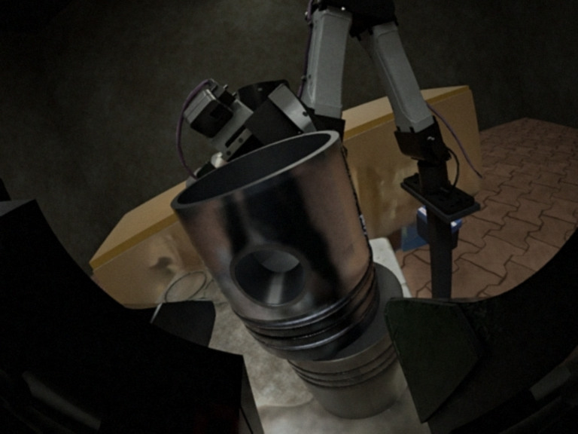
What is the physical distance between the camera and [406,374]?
0.090 metres

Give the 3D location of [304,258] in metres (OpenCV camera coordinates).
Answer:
(0.007, 0.019, 0.117)

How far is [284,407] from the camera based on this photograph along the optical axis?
0.752ft

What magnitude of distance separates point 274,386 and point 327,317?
7.57 inches

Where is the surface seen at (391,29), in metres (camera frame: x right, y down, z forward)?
(0.167, -0.304, 0.326)

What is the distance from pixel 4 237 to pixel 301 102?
10.54 inches

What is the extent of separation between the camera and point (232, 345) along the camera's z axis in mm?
340

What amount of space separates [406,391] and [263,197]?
0.236m

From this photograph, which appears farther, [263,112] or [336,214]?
[263,112]

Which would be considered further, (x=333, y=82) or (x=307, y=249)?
(x=333, y=82)

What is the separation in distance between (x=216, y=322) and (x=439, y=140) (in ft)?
1.625

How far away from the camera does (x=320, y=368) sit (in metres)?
0.150

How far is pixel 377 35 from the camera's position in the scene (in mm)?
328

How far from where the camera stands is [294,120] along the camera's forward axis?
0.802 ft

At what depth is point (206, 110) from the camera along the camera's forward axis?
247 millimetres

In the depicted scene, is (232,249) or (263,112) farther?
(263,112)

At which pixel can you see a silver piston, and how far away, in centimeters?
(296, 280), 13.6 centimeters

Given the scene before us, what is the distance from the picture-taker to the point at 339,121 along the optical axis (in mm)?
357
